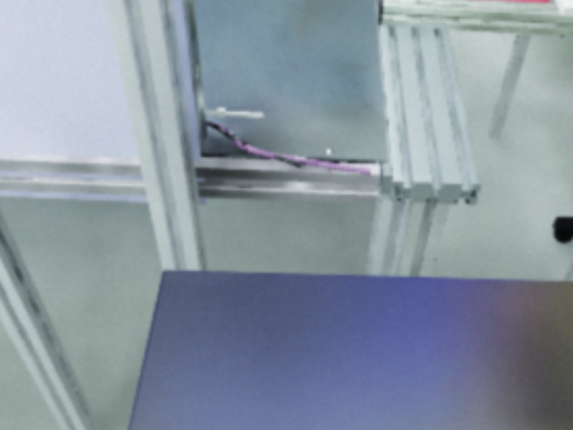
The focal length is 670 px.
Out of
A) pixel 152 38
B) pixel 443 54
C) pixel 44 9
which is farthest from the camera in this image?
pixel 443 54

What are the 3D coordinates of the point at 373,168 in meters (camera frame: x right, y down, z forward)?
(0.089, -0.048, 0.671)

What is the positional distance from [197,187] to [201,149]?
0.040 metres

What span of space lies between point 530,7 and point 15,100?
61.8 centimetres

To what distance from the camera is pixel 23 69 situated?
23.85 inches

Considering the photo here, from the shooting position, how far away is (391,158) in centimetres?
68.1

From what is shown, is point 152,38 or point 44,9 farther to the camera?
point 44,9

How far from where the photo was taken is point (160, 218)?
66.4 centimetres

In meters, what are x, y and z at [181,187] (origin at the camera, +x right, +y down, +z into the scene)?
(-0.096, -0.027, 0.630)

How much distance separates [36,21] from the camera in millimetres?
569

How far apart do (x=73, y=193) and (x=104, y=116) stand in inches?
4.65

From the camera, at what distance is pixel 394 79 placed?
2.577 ft

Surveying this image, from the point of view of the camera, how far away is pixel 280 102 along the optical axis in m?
0.735

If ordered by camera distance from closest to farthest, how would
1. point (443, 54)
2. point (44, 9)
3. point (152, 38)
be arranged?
point (152, 38) → point (44, 9) → point (443, 54)

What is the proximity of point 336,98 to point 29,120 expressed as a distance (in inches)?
12.23

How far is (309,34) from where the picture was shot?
825mm

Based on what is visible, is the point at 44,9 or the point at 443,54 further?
the point at 443,54

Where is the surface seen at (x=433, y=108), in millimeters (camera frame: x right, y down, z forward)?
(166, -121, 736)

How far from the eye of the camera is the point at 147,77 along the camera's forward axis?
0.554 meters

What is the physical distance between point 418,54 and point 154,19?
420mm

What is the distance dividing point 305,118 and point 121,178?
200mm

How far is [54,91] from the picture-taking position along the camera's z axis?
2.043 feet
